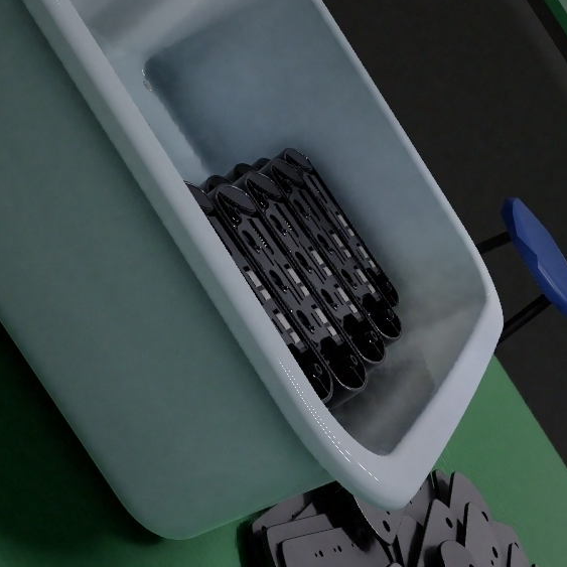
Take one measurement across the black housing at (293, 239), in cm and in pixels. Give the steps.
Physical span ≈ 8.6 cm
Endpoints: (246, 173), (382, 363)
Span in the image = √((382 − 246)² + (363 − 173)²) = 234 px
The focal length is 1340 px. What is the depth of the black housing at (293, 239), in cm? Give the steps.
Depth = focal length × physical span ÷ span in the image = 1340 × 8.6 ÷ 234 = 49.2 cm
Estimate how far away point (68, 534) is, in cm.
37.5
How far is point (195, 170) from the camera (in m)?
0.593
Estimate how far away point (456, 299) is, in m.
0.594
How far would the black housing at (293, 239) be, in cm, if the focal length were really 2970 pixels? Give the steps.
Depth = focal length × physical span ÷ span in the image = 2970 × 8.6 ÷ 234 = 109.2 cm
